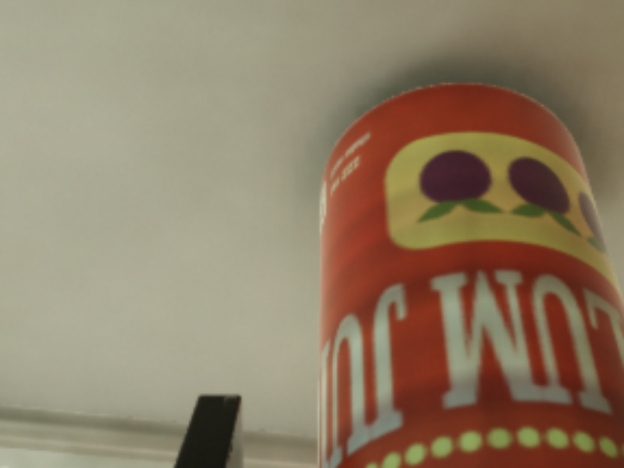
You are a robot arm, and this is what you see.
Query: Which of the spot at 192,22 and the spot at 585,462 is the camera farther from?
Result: The spot at 192,22
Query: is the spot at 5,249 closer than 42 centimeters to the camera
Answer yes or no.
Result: Yes
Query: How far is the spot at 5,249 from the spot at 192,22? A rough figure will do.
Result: 8 centimeters
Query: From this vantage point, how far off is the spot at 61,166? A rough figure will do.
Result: 21 centimeters
